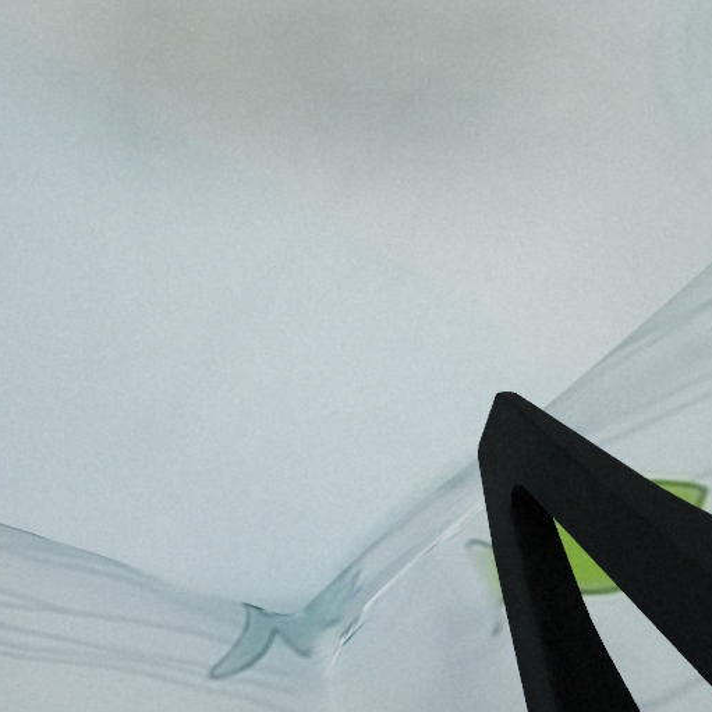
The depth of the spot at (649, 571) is 8.2 centimetres.
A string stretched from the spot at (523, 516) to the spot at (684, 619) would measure 3.8 centimetres.
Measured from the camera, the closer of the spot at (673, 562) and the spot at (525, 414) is the spot at (673, 562).
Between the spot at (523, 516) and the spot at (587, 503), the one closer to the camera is the spot at (587, 503).
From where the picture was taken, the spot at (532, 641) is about 10.8 centimetres away.
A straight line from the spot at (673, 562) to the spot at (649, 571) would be 0.4 centimetres long.
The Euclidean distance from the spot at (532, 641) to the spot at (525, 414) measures 3.1 centimetres.
